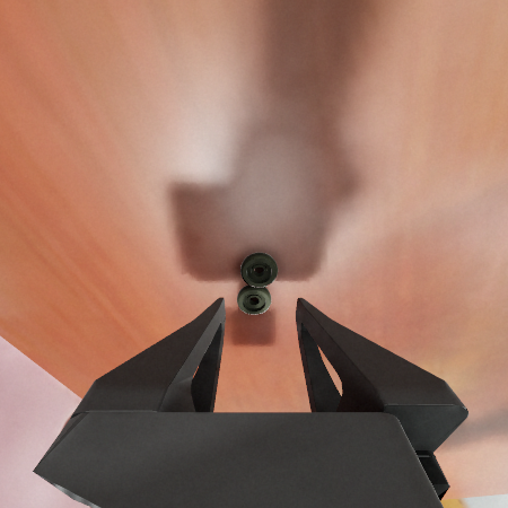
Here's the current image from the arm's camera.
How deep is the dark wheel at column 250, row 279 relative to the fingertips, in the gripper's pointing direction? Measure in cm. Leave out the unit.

4.1

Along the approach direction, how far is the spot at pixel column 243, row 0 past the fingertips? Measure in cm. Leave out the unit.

4.8

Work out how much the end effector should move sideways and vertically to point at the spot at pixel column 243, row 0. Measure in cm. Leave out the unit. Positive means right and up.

(-0.9, 13.6)

